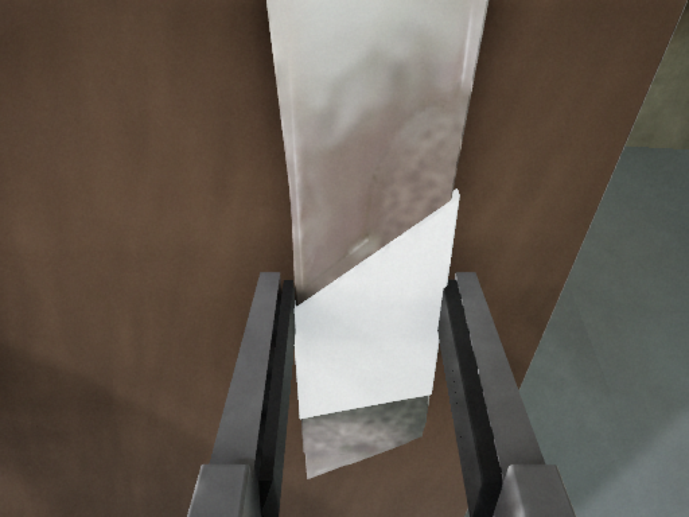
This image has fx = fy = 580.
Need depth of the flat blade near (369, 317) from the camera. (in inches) Depth: 4.7 in.
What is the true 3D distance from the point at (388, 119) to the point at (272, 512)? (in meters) It's about 0.064 m.
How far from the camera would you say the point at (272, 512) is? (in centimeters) Approximately 8.8 cm.
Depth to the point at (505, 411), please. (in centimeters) Looks like 9.2 cm.
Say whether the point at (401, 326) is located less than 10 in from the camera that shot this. Yes
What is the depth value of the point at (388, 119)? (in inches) The camera is 3.7 in from the point at (388, 119).
